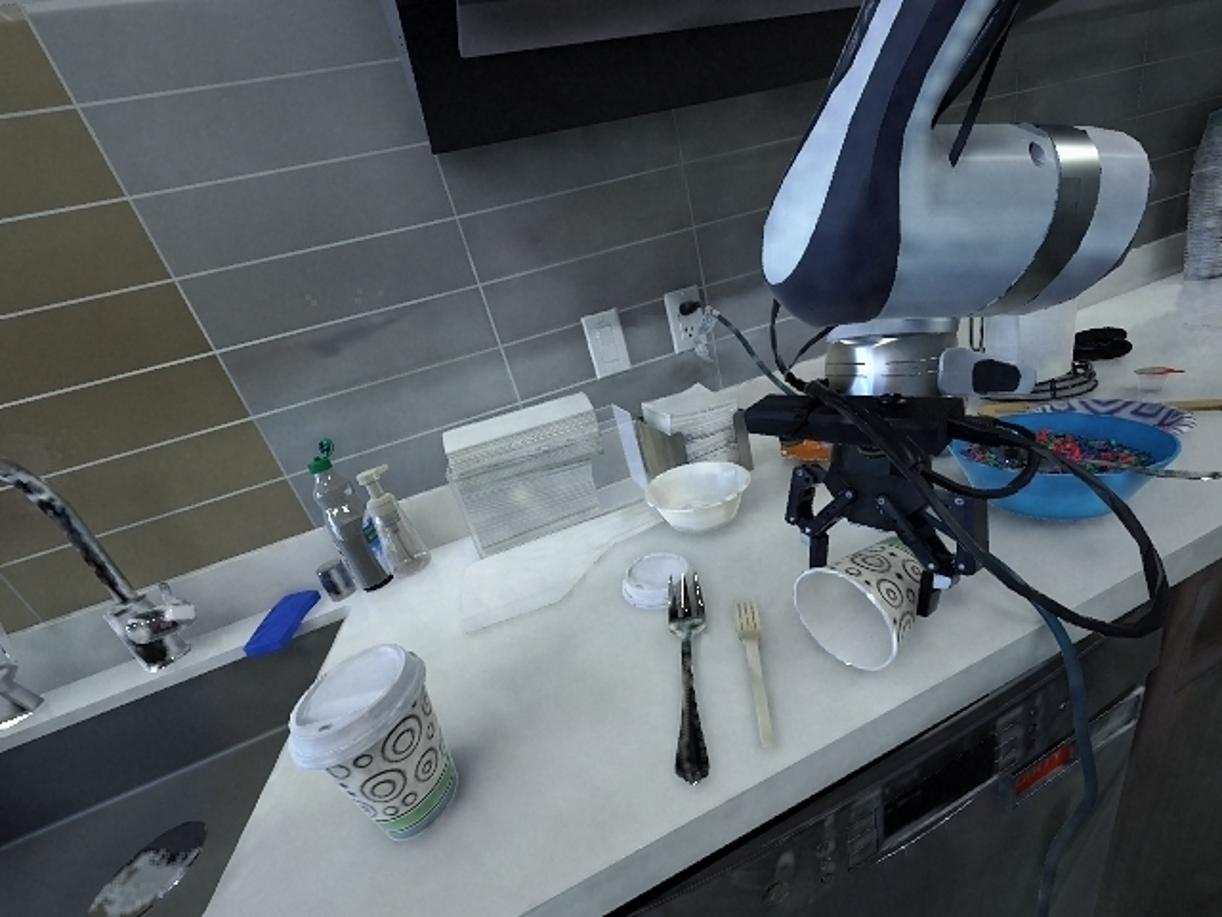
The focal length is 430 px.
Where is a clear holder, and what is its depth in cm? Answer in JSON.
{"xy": [522, 497], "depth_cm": 69.2}
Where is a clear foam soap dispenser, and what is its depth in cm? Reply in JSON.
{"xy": [400, 558], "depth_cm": 69.3}
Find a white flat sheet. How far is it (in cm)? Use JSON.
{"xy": [554, 570], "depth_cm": 61.1}
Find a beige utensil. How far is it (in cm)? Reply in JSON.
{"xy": [749, 640], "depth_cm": 39.9}
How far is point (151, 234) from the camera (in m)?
0.58
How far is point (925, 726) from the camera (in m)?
0.34
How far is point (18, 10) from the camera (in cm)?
50.0
